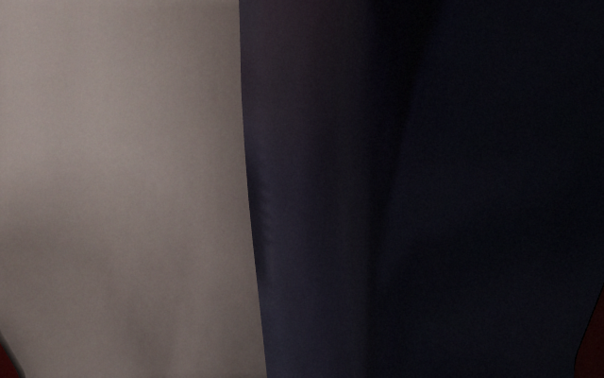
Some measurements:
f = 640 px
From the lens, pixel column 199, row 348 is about 163 mm away.
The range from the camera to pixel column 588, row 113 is 171 mm.
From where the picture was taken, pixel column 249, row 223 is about 160 mm away.
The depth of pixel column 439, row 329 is 171 mm.
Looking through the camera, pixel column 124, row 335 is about 157 mm away.
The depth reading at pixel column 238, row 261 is 161 mm.
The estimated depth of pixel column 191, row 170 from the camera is 154 mm.
